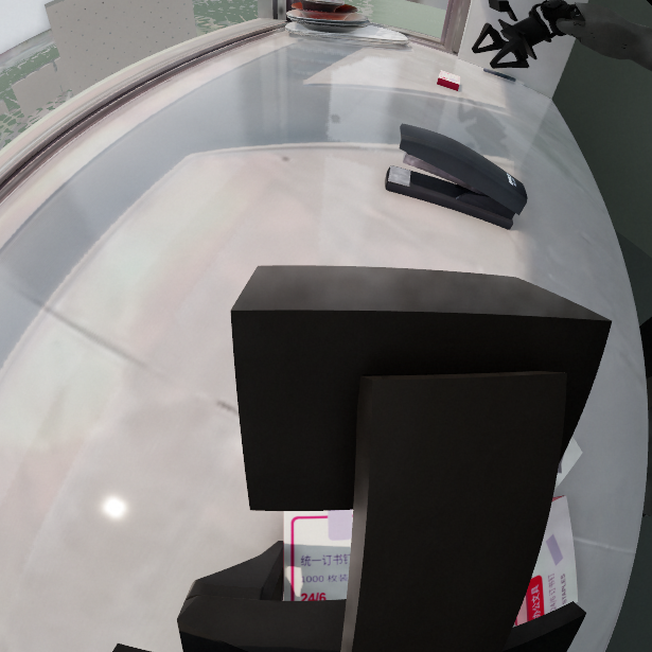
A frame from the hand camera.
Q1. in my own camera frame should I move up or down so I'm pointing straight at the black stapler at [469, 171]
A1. up

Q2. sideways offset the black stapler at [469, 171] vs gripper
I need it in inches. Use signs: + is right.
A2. 4.8

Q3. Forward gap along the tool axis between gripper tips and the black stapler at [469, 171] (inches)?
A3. 2.8

